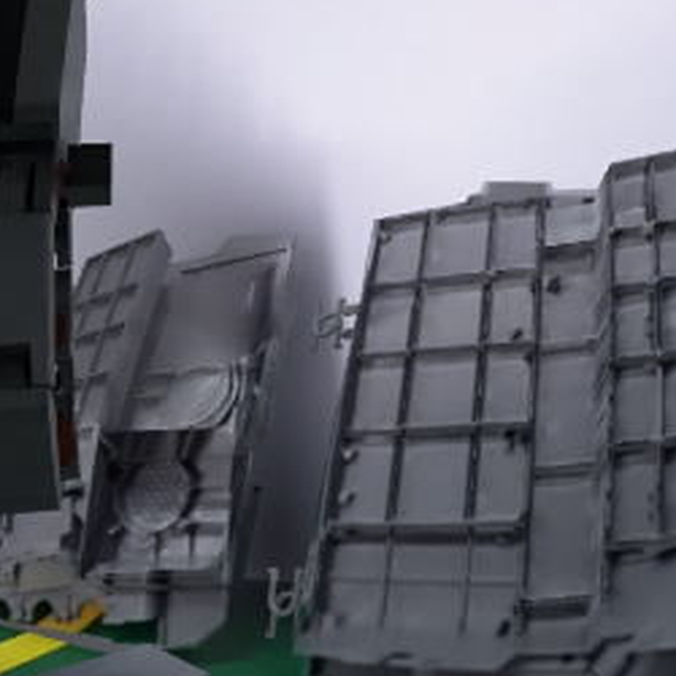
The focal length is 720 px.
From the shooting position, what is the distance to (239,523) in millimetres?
524

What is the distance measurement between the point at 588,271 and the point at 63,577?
0.462 meters

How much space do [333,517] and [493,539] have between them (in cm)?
10.7

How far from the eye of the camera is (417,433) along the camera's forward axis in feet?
1.497

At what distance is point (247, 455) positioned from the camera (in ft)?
1.818

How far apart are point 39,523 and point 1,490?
32.1 centimetres

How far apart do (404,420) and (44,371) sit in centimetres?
24.6

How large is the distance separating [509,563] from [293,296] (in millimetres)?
327

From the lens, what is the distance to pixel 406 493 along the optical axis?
43.9cm

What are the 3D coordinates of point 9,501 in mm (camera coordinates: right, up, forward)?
(-137, -62, 271)

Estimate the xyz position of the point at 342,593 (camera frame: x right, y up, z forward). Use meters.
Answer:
(0.000, -0.157, 0.427)

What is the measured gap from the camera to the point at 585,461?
15.22 inches

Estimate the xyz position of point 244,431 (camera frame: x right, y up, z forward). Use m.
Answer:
(-0.074, -0.071, 0.558)

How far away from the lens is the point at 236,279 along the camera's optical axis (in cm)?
67.3

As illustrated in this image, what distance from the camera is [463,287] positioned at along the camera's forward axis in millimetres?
496

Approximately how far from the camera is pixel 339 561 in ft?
1.439

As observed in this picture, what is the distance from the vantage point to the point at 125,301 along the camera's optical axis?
2.122 feet
